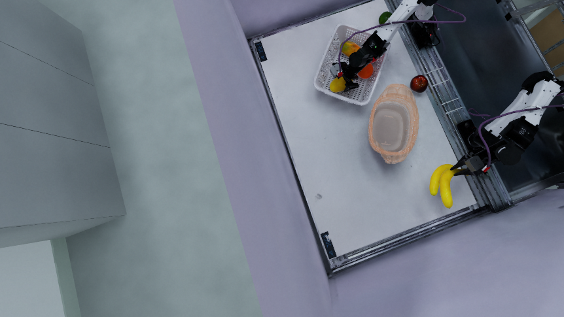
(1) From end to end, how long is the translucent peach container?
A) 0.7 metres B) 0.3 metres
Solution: B)
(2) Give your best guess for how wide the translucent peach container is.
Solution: 0.2 metres
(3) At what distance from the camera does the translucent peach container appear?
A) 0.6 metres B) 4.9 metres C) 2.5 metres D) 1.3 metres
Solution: D)
